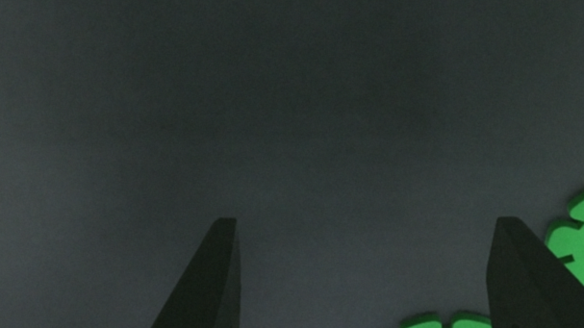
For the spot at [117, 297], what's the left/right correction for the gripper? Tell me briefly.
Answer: 1.8 in to the left.
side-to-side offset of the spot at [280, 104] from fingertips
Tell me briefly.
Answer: 0.5 in to the left.
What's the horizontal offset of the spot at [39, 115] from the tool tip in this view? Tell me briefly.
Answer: Should be 2.1 in to the left.
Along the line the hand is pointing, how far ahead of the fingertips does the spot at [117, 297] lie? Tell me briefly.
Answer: 0.8 in in the pointing direction.
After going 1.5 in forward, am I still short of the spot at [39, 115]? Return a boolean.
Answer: false
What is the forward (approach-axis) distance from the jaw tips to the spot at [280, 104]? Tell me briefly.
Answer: 0.9 in.
